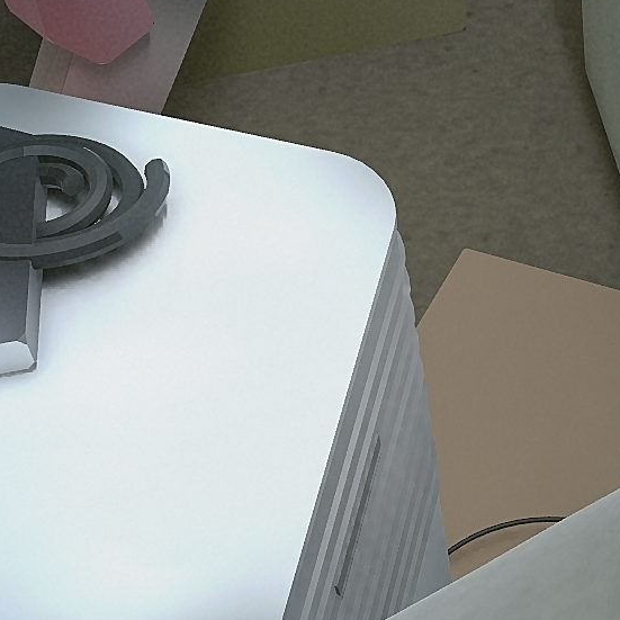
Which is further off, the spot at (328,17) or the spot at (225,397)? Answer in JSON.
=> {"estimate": "spot at (328,17)"}
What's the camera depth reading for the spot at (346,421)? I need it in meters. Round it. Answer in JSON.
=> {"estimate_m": 1.0}
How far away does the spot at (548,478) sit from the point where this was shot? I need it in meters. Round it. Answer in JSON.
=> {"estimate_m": 1.7}
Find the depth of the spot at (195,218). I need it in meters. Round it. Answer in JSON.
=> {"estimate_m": 1.1}
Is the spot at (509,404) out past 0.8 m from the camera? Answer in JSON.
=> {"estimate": true}
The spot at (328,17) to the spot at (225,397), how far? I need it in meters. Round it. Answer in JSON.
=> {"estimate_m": 1.1}
